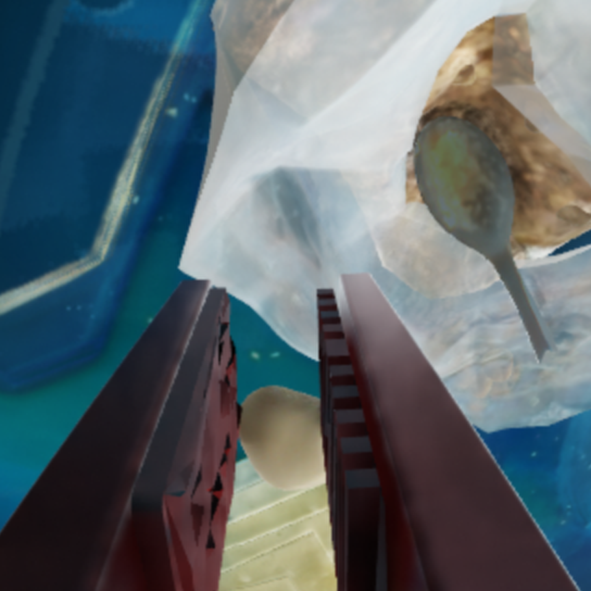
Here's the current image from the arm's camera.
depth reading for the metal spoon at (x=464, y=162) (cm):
17
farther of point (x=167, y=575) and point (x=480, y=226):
point (x=480, y=226)
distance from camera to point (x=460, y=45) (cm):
15
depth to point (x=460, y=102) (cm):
17
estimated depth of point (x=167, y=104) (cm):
16
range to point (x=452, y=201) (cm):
17
